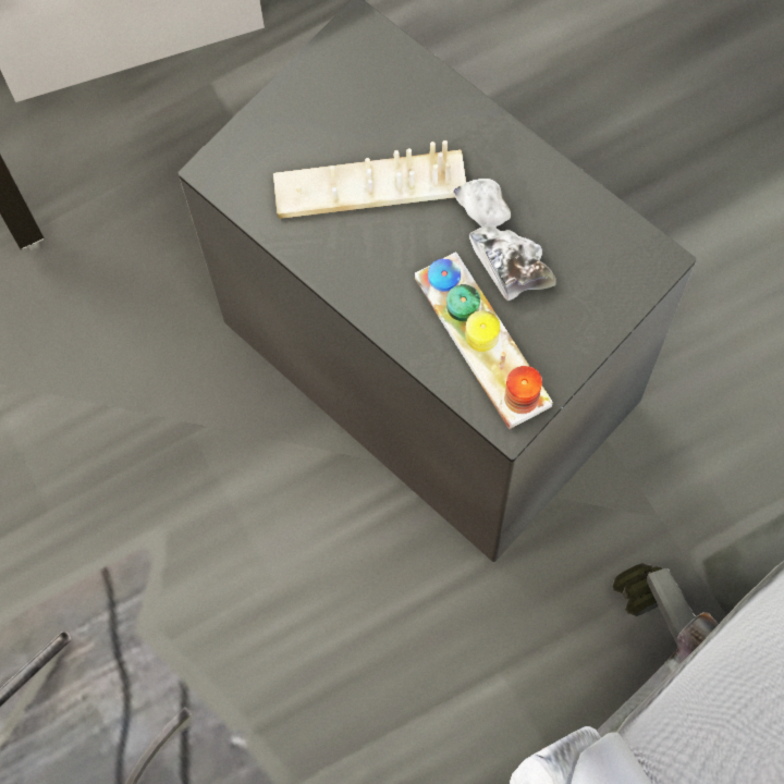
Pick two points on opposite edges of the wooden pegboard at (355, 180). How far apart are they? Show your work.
Real span ≈ 21.5 cm
Edge pixels: (275, 190), (463, 167)
Span in pixels = √((463 − 275)² + (190 − 167)²) = 189 px
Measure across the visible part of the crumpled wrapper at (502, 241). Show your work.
Real span ≈ 14.4 cm
Edge pixels: (465, 182), (533, 289)
Span in pixels = √((533 − 465)² + (289 − 182)²) = 127 px
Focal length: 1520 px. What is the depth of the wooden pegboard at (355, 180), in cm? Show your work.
Depth = focal length × real span ÷ span in pixels = 1520 × 21.5 ÷ 189 = 172.9 cm
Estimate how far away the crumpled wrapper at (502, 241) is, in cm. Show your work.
Depth = focal length × real span ÷ span in pixels = 1520 × 14.4 ÷ 127 = 172.3 cm
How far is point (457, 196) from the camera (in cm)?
170.5
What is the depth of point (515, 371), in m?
1.57
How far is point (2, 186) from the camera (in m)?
2.09
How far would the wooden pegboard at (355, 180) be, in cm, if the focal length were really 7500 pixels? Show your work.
Depth = focal length × real span ÷ span in pixels = 7500 × 21.5 ÷ 189 = 853.2 cm
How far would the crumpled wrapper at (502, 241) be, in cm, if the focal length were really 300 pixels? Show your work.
Depth = focal length × real span ÷ span in pixels = 300 × 14.4 ÷ 127 = 34.0 cm
